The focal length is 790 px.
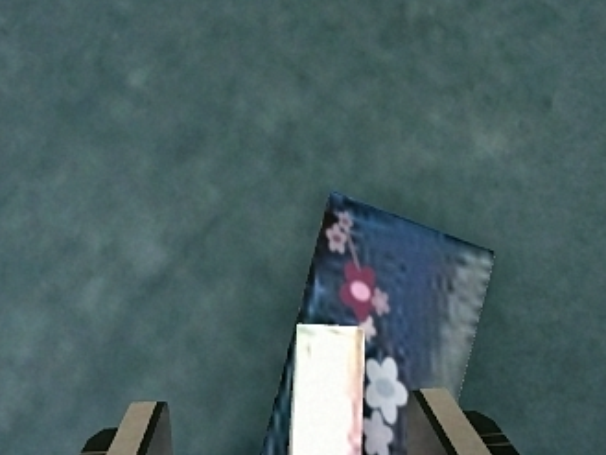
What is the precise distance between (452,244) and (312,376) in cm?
6.2

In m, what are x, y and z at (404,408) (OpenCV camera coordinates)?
(0.030, 0.054, 0.230)

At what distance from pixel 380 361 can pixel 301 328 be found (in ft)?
0.09

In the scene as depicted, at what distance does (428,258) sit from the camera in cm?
24.5

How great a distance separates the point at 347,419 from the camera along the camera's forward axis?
0.22 meters

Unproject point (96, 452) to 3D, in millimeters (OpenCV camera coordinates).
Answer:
(-36, 40, 134)

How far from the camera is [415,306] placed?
24.0cm

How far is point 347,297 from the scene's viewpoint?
0.788 ft

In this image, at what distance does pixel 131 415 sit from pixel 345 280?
4.42 inches

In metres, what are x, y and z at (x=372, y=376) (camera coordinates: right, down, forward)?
(0.021, 0.045, 0.232)

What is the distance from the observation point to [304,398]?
22.2cm

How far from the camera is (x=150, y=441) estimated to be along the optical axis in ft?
0.42

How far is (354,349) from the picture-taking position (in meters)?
0.23

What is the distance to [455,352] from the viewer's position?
9.29 inches

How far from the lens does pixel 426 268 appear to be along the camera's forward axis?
24.4 centimetres
